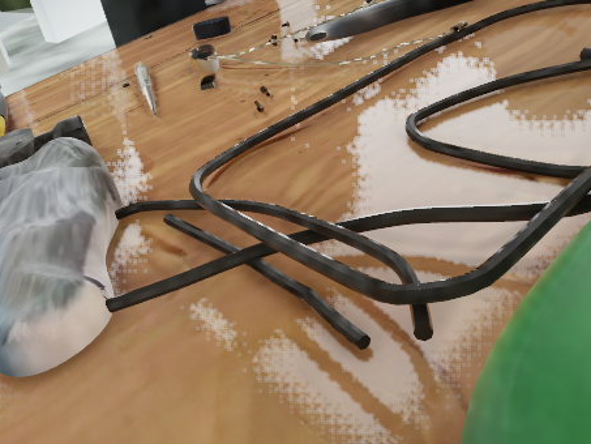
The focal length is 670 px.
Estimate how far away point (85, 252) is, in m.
0.356
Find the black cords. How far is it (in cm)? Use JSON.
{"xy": [517, 252], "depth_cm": 22.8}
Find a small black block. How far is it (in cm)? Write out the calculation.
Position in the image: (206, 31)
Endpoints: (193, 32), (230, 23)
Apparent span = sqrt((230 - 193)**2 + (32 - 23)**2) = 38 px
Actual span ~ 4.2 cm
Distance from the camera = focal length * actual span / apparent span = 670 * 4.2 / 38 = 74.1 cm
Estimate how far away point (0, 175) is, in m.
0.433
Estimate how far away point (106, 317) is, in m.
0.313
